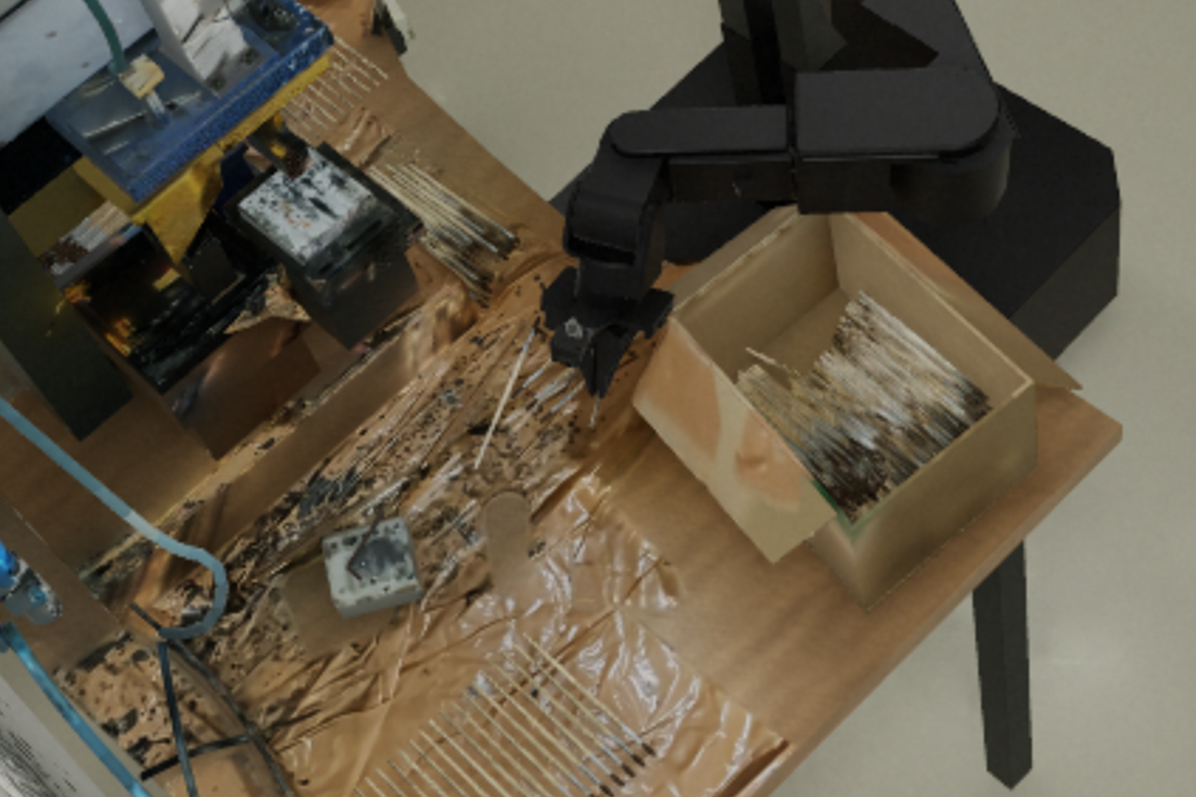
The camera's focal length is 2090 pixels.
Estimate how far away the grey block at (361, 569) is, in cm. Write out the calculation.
Physical span ≈ 8.6 cm
Edge pixels: (328, 577), (415, 557)
Apparent span = √((415 - 328)² + (577 - 557)²) = 89 px
Distance from the camera = focal length · physical span / apparent span = 2090 · 8.6 / 89 = 202.0 cm
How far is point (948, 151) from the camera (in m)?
1.667
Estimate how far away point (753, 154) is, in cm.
171.7
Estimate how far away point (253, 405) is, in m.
2.005
